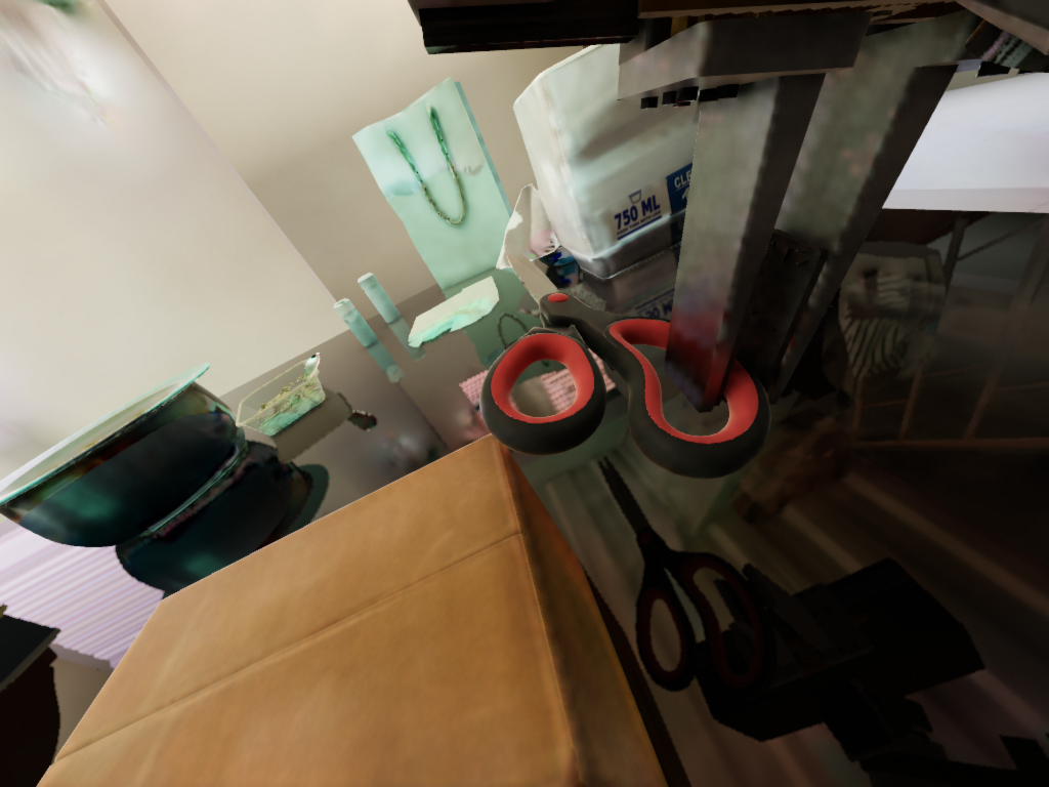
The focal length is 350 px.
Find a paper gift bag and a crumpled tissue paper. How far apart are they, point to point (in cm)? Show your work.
Paper gift bag: pixel (448, 178), depth ≈ 61.6 cm
Crumpled tissue paper: pixel (437, 323), depth ≈ 54.9 cm
Offset in the image plane ≈ 27.0 cm
Depth offset = 61.6 - 54.9 = 6.7 cm
Straight-line distance = sqrt(offset in the image plane^2 + depth offset^2) = sqrt(27.0^2 + 6.7^2) = 27.8 cm
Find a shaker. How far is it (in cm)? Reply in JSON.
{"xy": [386, 307], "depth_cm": 68.0}
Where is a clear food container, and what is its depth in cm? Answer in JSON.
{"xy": [245, 414], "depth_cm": 49.6}
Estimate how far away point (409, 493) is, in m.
0.112
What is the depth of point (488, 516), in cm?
9.1
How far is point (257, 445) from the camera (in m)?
0.472
